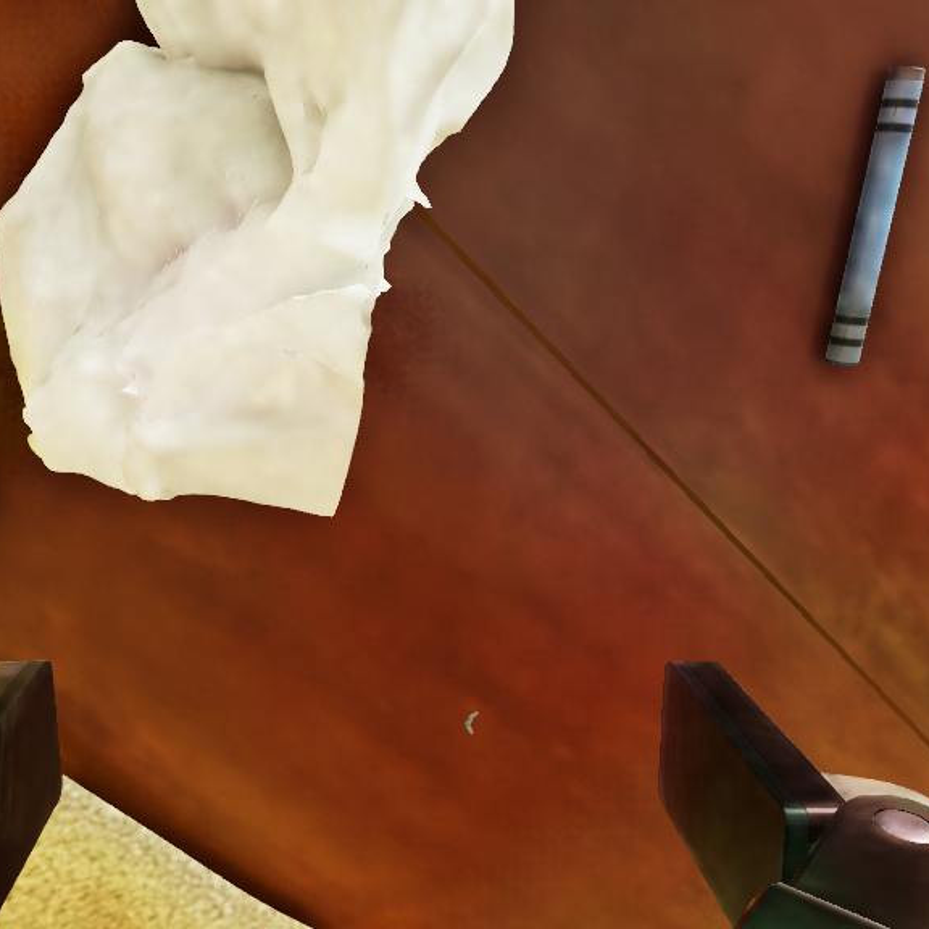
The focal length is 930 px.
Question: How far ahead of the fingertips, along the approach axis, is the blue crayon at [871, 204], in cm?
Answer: approx. 10.4cm

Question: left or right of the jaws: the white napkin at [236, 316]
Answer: left

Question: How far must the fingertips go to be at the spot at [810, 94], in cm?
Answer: approx. 18.5cm

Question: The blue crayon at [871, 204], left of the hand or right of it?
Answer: right

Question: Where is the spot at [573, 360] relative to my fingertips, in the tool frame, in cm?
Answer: 5.6cm right; 4.0cm up; 10.6cm forward

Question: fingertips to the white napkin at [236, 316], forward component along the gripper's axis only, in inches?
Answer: approx. 1.8in

